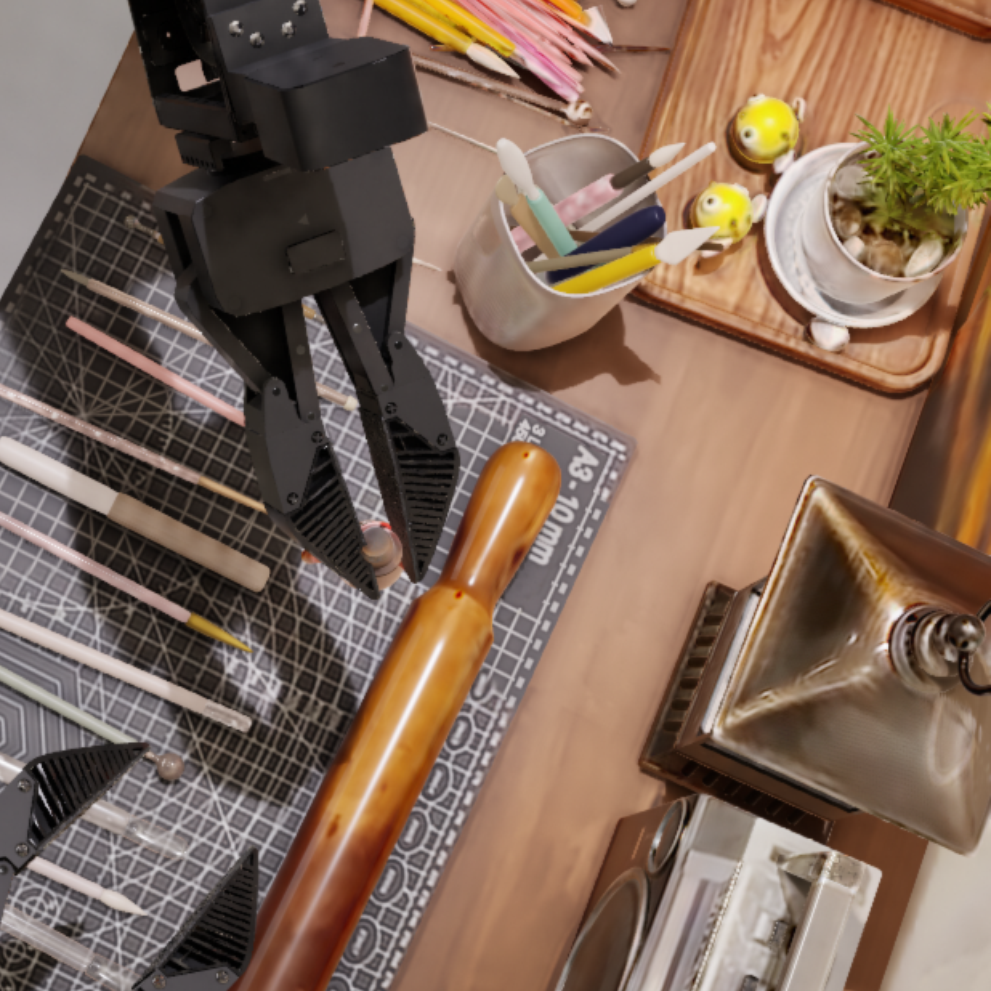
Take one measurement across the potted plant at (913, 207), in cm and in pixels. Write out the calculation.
Actual size ≈ 7.3 cm
Opposite edges: (833, 163), (966, 236)
Size in the image = √((966 - 833)² + (236 - 163)²) = 152 px
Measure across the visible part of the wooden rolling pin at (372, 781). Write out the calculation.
Actual size ≈ 4.1 cm
Opposite edges: (332, 762), (415, 802)
Size in the image = √((415 - 332)² + (802 - 762)²) = 92 px
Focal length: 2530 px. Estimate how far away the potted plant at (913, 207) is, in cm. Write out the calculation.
Depth = focal length · actual size / size in the image = 2530 · 7.3 / 152 = 121.5 cm
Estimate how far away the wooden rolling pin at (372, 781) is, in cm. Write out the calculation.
Depth = focal length · actual size / size in the image = 2530 · 4.1 / 92 = 112.8 cm
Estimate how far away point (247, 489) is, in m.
1.177
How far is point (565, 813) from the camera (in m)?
1.176
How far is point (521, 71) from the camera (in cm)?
125.3
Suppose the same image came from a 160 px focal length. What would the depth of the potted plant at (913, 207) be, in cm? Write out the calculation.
Depth = focal length · actual size / size in the image = 160 · 7.3 / 152 = 7.7 cm
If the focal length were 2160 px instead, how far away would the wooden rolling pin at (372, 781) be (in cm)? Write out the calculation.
Depth = focal length · actual size / size in the image = 2160 · 4.1 / 92 = 96.3 cm
